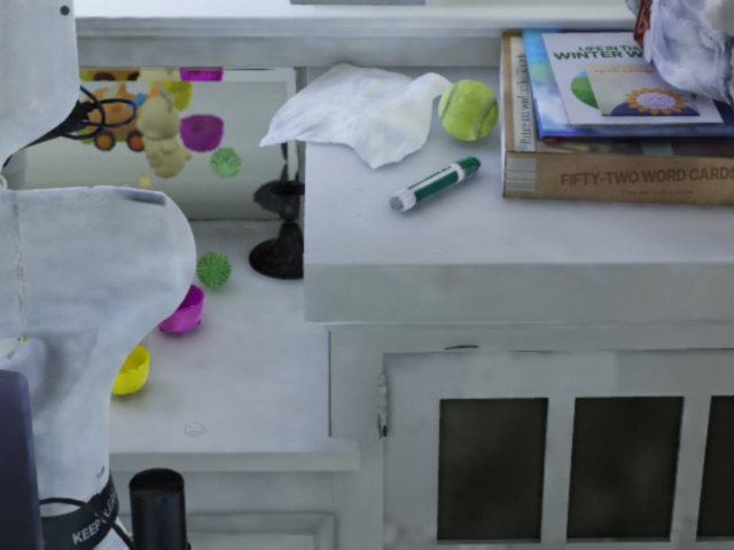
The straight-line distance between the white crumpled sheet @ (334, 101) and the green marker @ (426, 190) is 0.21 m.
The straight-line distance between the yellow green tennis ball @ (478, 116) and the blue book @ (548, 127) is 0.10 m.
The straight-line distance between the black candle holder @ (287, 262) and the spot at pixel (85, 518) is 0.70 m.
The straight-line distance between the spot at pixel (528, 29) and the spot at pixel (451, 75) is 0.10 m.
The straight-line distance between the spot at pixel (194, 303) and the spot at pixel (487, 15) is 0.45 m.
The straight-line distance between the spot at pixel (548, 107) and the spot at pixel (641, 167) is 0.13 m.
